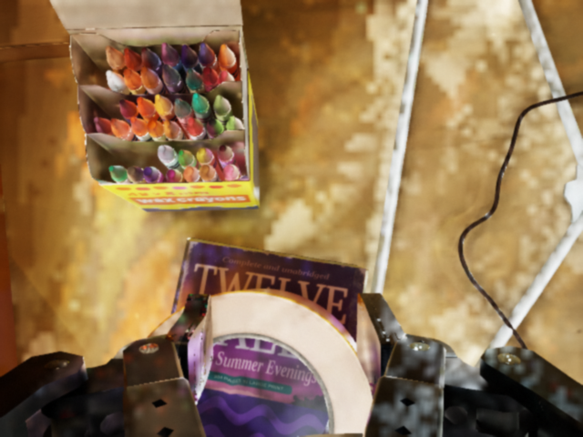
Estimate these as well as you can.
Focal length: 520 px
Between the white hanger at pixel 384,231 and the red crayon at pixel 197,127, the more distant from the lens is the white hanger.
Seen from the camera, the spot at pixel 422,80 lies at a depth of 13.5 inches.
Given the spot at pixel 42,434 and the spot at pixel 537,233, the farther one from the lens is the spot at pixel 537,233.
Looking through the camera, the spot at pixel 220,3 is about 8.0 inches away.
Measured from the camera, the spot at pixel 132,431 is 3.2 inches away.
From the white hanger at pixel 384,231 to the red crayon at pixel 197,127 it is 5.5 inches.
